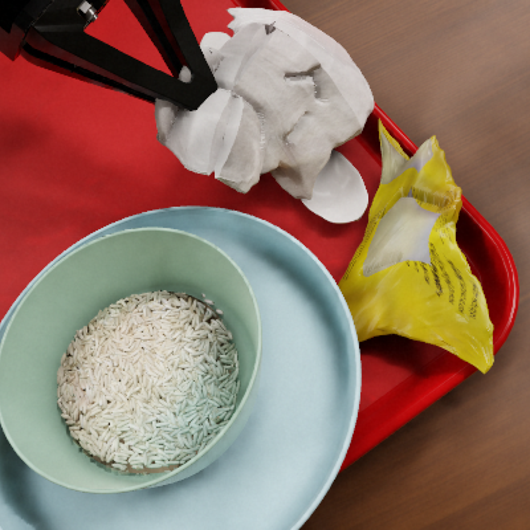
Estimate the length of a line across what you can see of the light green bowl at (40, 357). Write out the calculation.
Actual size ≈ 11.7 cm
Opposite edges: (128, 229), (128, 491)
Size in the image = 491 - 229 = 262 px
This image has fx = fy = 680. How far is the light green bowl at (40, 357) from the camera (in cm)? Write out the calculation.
Distance = focal length · actual size / size in the image = 680 · 11.7 / 262 = 30.4 cm
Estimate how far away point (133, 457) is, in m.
0.304
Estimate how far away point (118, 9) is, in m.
0.439
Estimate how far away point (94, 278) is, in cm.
33.0
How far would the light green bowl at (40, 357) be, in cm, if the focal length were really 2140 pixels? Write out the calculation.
Distance = focal length · actual size / size in the image = 2140 · 11.7 / 262 = 95.6 cm
